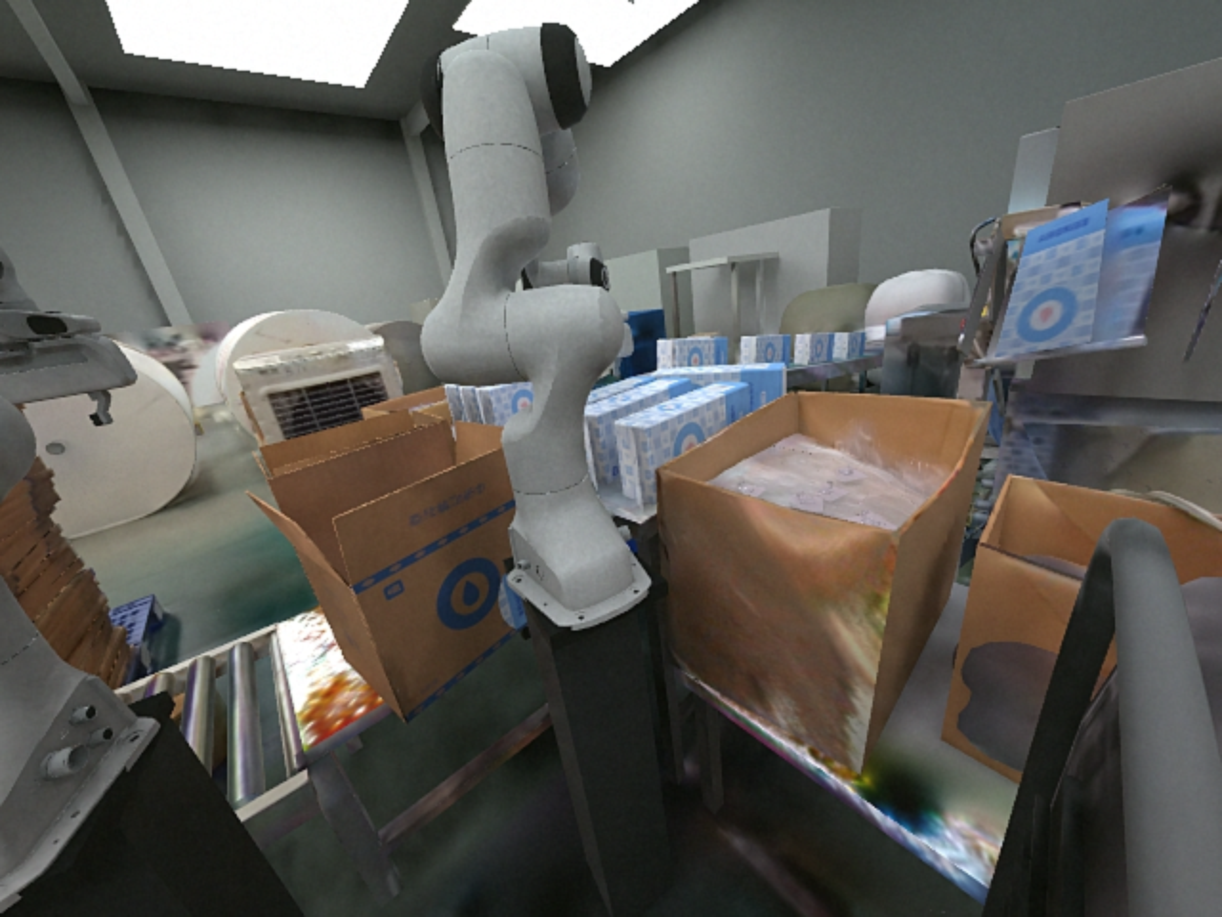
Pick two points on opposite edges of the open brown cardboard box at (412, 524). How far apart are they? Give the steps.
Physical size: about 53.1 cm
Opposite edges: (366, 446), (490, 654)
Size in pixels = sqrt((490 - 366)^2 + (654 - 446)^2) = 242 px
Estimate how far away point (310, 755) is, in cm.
80.4
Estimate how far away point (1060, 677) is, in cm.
35.3
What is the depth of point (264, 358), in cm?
189.3
